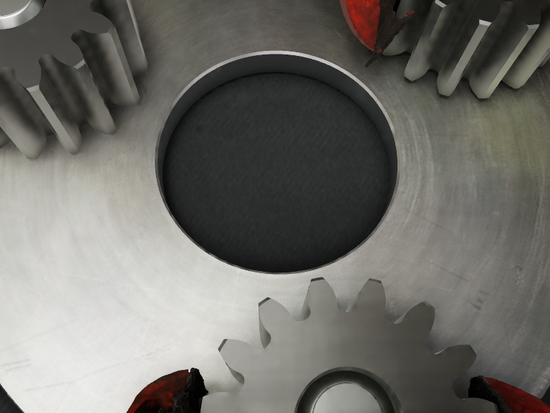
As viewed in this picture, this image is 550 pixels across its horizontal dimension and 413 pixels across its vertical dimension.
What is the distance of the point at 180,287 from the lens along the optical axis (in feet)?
0.379

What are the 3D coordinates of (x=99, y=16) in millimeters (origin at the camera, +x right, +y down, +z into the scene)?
(-31, -34, 107)

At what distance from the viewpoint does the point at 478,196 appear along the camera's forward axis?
0.124 m

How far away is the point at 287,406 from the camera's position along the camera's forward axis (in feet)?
0.274

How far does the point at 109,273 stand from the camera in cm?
11.6

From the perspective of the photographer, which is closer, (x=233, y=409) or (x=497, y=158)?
(x=233, y=409)

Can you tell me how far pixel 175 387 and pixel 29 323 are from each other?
40 mm

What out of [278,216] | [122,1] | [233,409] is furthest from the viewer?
[278,216]

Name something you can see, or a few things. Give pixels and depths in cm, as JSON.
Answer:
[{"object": "silver gear", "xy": [379, 354], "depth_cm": 8.6}]

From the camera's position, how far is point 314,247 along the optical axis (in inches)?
5.04

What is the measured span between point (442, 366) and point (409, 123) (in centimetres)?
6.0

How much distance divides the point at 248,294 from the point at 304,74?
0.056 meters

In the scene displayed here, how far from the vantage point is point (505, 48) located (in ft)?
0.379

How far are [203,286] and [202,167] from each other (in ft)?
0.099

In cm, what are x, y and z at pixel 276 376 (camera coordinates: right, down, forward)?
(0.0, 2.4, 8.5)

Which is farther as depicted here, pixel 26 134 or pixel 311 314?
pixel 26 134

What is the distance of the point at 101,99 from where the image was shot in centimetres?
11.5

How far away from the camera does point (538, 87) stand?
0.134 m
